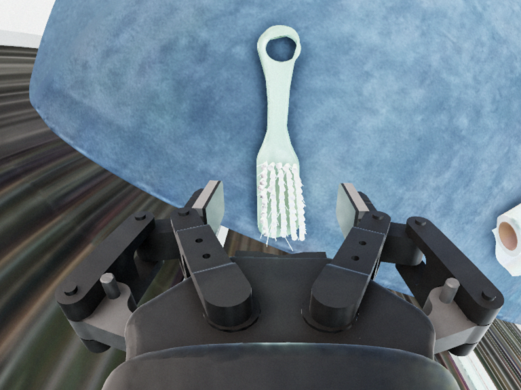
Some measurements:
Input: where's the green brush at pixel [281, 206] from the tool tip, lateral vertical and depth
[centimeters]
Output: right 0.1cm; down 2.1cm; forward 3.1cm
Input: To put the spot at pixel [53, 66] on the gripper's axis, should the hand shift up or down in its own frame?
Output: up
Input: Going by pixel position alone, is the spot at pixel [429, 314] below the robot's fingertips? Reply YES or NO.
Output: YES
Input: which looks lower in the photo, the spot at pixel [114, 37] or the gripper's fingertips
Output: the gripper's fingertips
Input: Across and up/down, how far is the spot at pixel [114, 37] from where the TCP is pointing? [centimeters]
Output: left 13.1cm; up 10.9cm
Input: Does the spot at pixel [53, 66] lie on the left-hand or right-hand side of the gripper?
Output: left
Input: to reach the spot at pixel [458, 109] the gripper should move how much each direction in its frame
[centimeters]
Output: right 14.9cm; up 4.9cm; forward 5.6cm
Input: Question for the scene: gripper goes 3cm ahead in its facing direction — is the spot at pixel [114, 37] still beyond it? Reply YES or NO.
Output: YES
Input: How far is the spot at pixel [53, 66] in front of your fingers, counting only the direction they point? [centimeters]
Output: 5.3cm
